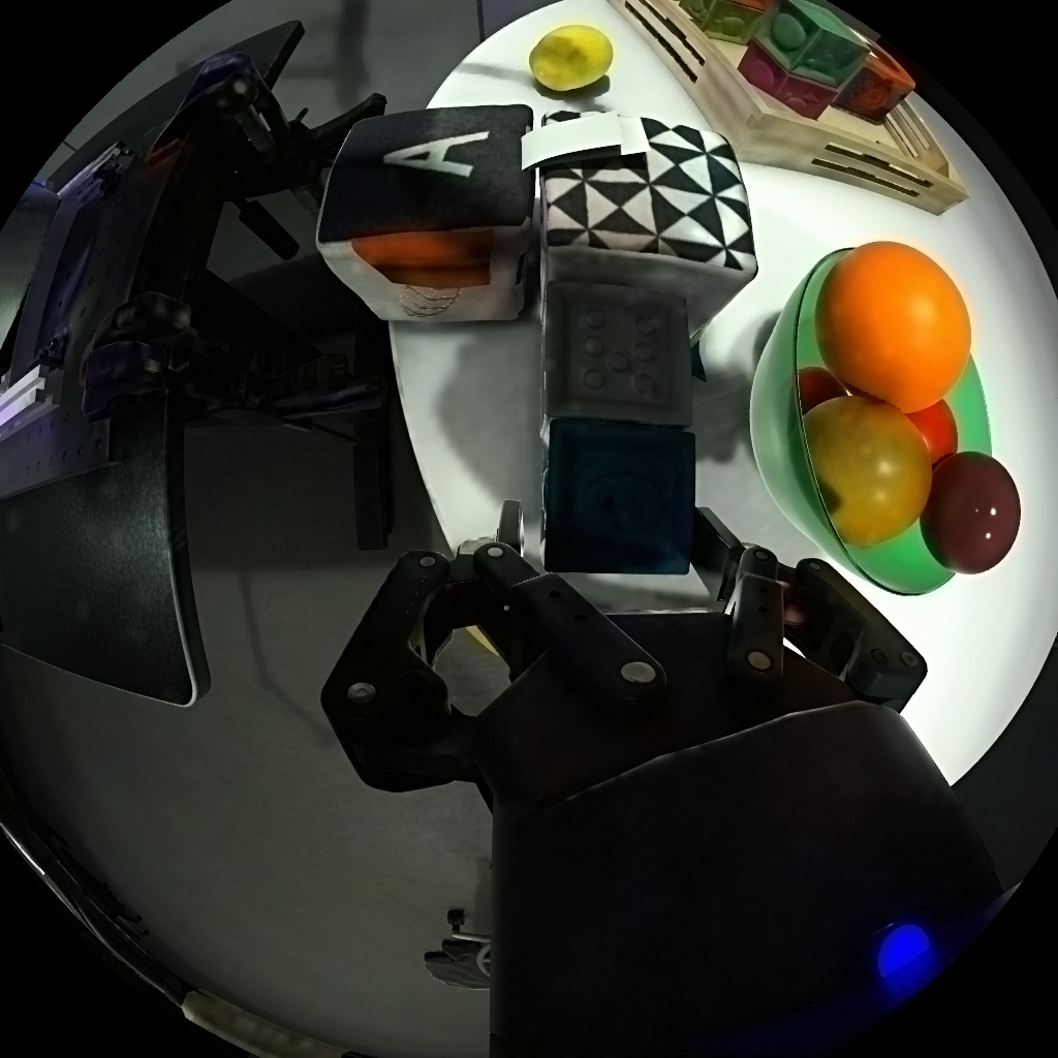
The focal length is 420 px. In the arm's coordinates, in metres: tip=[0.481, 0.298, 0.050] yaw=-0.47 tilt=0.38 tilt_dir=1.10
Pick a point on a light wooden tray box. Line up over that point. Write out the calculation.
Light wooden tray box: pixel (773, 124)
Going straight down, the gripper lands at: (593, 513)
Offset right in the picture ≈ 0.111 m
Offset up in the picture ≈ 0.249 m
Picture right, in the arm's axes = (cos(yaw), sin(yaw)) = (cos(-0.47), sin(-0.47)) = (0.892, -0.453)
Picture up, in the arm's axes = (-sin(yaw), cos(yaw)) = (0.453, 0.892)
Move = offset right × picture right + offset up × picture up = 0.111 × (0.892, -0.453) + 0.249 × (0.453, 0.892) = (0.212, 0.172) m
Goal = tip + move = (0.481, 0.298) + (0.212, 0.172) = (0.693, 0.470) m
Distance to move = √(0.212² + 0.172²) = 0.273 m
Lined up before moving (within 0.02 m)? 0.273 ≥ 0.02, so no
